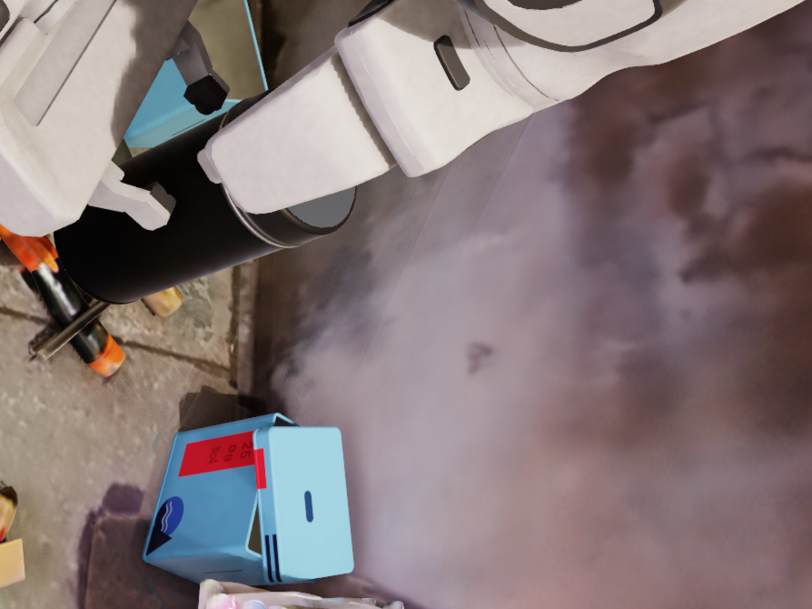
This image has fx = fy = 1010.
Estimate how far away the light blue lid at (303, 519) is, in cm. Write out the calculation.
True size ≈ 11.4 cm
Opposite edges: (294, 426), (309, 578)
Size in the image = √((309 − 294)² + (578 − 426)²) = 153 px
Depth = focal length × true size ÷ size in the image = 1010 × 11.4 ÷ 153 = 75.3 cm
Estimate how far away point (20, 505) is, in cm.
74.5
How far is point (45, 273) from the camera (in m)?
0.784
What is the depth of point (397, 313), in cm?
84.9
